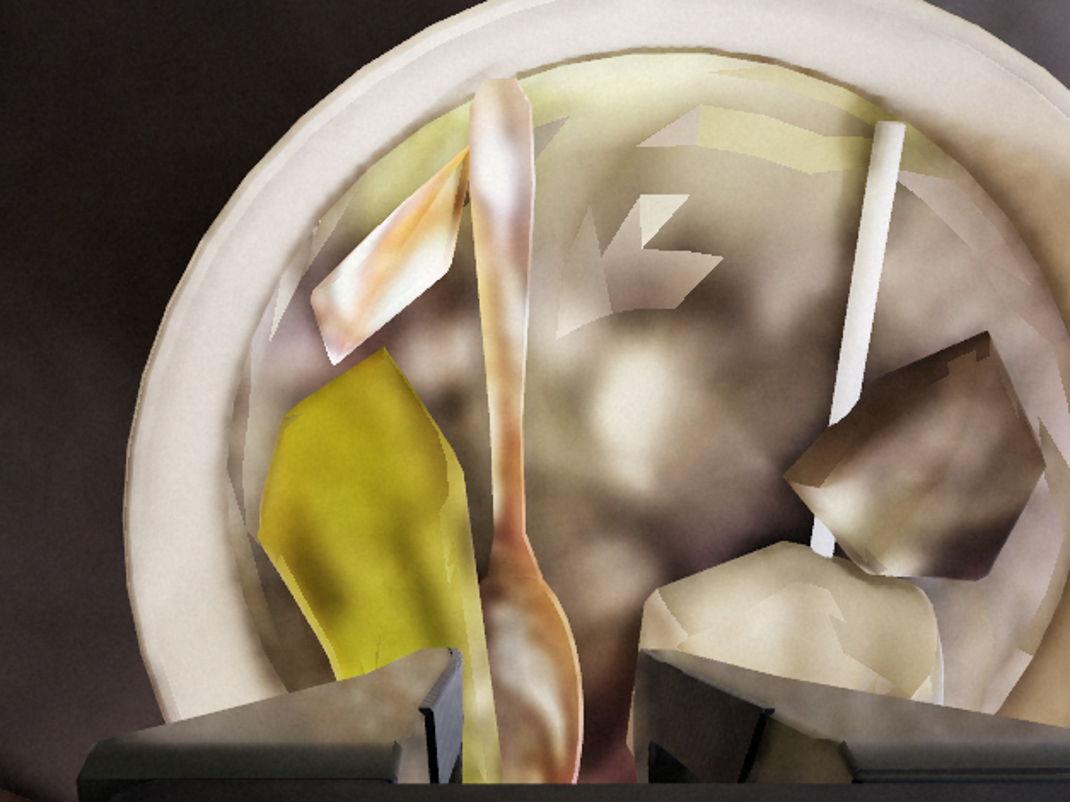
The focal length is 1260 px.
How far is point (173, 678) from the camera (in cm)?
24.7
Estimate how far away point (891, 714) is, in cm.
9.6
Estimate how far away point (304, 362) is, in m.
0.268
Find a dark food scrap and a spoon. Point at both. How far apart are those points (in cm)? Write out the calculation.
Dark food scrap: at (947, 495), depth ~ 26.3 cm
Spoon: at (531, 681), depth ~ 28.0 cm
Offset across the image ~ 9.5 cm
Depth offset = 28.0 - 26.3 = 1.7 cm
Total distance = sqrt(offset across the image**2 + depth offset**2) = sqrt(9.5**2 + 1.7**2) = 9.7 cm
